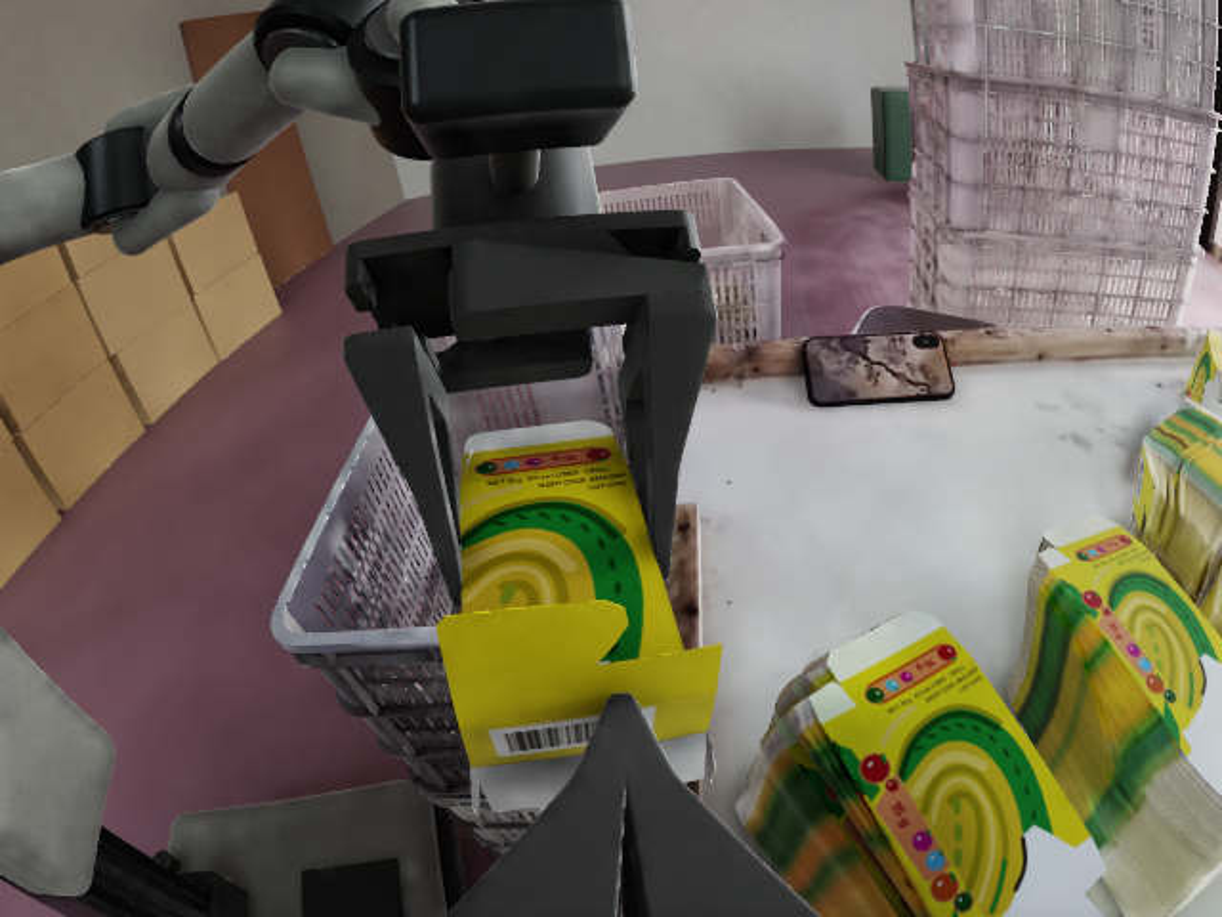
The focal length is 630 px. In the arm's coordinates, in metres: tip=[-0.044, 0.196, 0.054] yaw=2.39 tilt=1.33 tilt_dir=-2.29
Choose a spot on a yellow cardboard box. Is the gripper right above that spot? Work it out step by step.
Yellow cardboard box: at (547, 545)
Spot straight below the gripper: (633, 755)
Gap right in the picture ~ -0.022 m
Gap up in the picture ~ 0.064 m
Picture right, in the arm's axes = (cos(yaw), sin(yaw)) = (cos(2.39), sin(2.39)) = (-0.731, 0.683)
Picture up, in the arm's axes = (-sin(yaw), cos(yaw)) = (-0.683, -0.731)
Move = gap right * picture right + gap up * picture up = -0.022 * (-0.731, 0.683) + 0.064 * (-0.683, -0.731) = (-0.028, -0.062) m
Target = tip + move = (-0.044, 0.196) + (-0.028, -0.062) = (-0.072, 0.134) m
Length of the move = sqrt((-0.028)**2 + (-0.062)**2) = 0.068 m
Lined up (within 0.02 m)? 0.068 >= 0.02, so no
